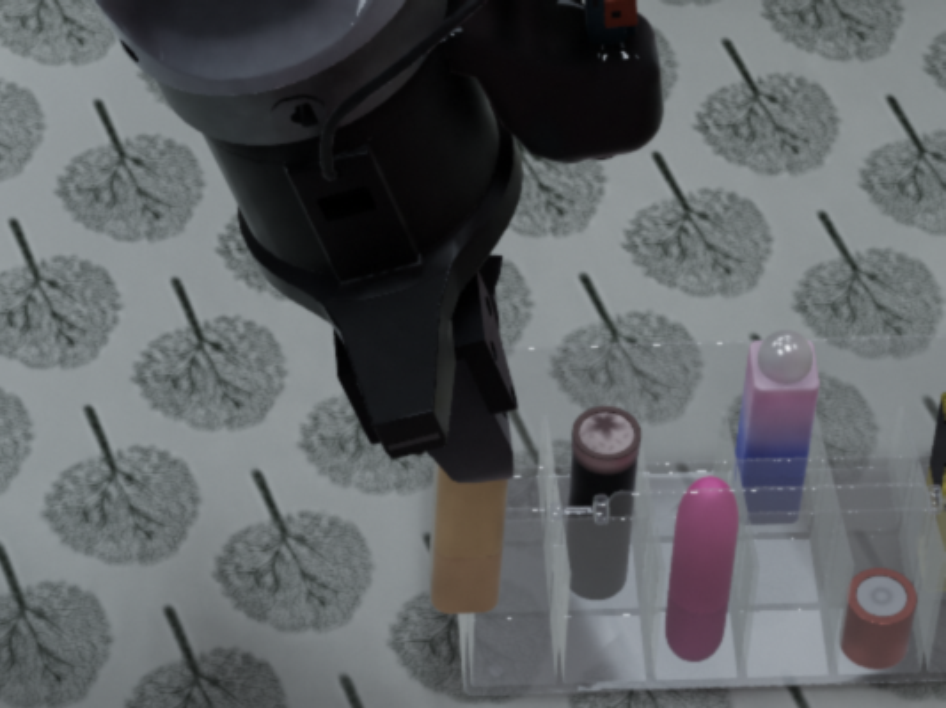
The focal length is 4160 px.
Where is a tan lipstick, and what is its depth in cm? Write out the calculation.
Pixel: (457, 584)
Edges: (429, 569), (500, 572)
Size in the image = √((500 − 429)² + (572 − 569)²) = 71 px
Physical size ≈ 2.0 cm
Distance from the camera = focal length × physical size / size in the image = 4160 × 2.0 / 71 = 117.2 cm
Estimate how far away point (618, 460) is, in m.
1.27
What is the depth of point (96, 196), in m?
1.44
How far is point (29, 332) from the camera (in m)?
1.40
